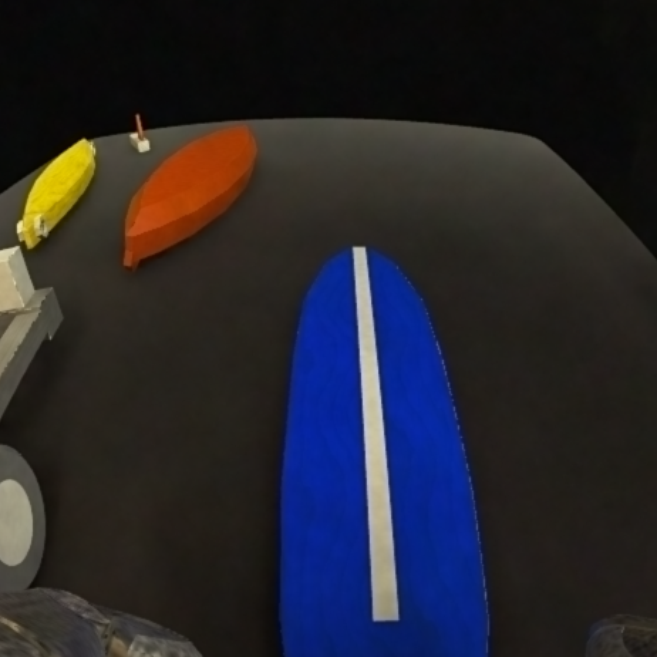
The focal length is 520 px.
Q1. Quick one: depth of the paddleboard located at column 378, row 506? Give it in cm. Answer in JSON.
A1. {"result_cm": 13.1}

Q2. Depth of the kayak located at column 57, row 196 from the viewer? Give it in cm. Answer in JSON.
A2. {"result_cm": 35.4}

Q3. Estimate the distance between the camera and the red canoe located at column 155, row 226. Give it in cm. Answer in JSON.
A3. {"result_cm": 27.8}

